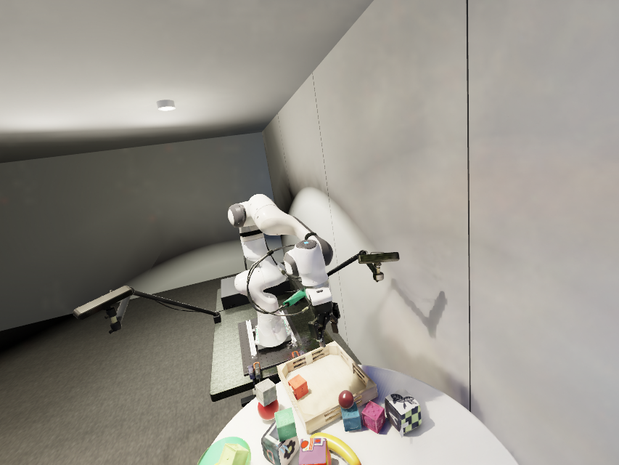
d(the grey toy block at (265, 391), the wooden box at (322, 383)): 10in
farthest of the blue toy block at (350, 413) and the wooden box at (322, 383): the wooden box
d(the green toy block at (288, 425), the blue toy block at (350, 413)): 8in
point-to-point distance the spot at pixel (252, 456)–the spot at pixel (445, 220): 45in
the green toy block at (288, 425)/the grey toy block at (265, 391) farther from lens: the grey toy block
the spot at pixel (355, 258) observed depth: 61in
